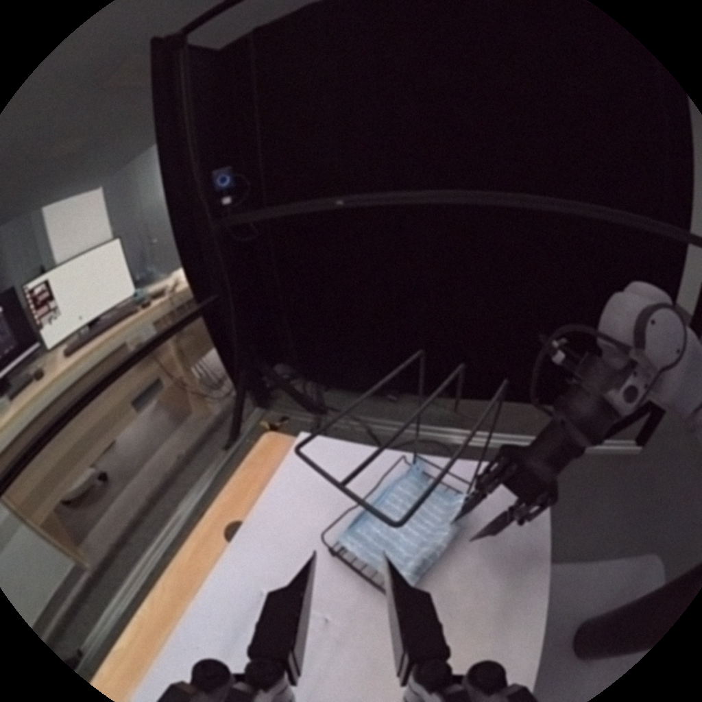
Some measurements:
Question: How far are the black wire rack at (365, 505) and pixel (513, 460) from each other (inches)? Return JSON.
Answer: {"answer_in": 7.0}

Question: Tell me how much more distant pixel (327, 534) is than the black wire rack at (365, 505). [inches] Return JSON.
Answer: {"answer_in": 8.6}

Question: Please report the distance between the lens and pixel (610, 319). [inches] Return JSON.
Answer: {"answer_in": 7.7}

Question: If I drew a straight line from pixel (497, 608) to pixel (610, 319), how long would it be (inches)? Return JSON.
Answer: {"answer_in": 14.9}

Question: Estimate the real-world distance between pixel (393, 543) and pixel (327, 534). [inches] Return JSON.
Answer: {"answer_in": 4.8}

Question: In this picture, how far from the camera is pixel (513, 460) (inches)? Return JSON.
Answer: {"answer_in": 10.1}

